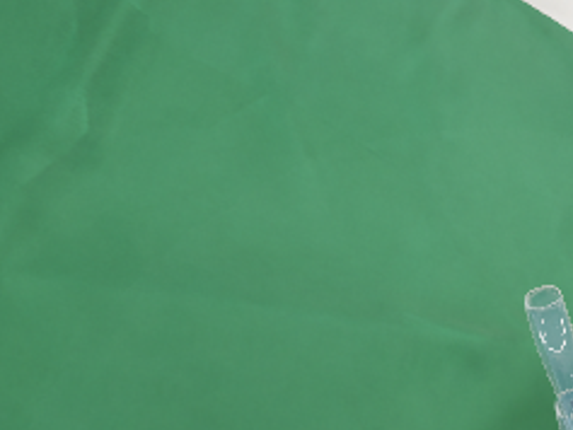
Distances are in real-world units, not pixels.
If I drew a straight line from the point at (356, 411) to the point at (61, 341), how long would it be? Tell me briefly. Somewhere around 110 mm.
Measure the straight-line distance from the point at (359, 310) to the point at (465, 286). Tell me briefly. About 63 mm, straight-line.
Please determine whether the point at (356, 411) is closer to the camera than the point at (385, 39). Yes.
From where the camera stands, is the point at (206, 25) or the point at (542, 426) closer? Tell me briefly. the point at (542, 426)
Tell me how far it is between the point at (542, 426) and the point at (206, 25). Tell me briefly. Around 254 mm.
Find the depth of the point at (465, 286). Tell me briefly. 415 mm or so.
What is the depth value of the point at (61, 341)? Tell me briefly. About 338 mm from the camera.
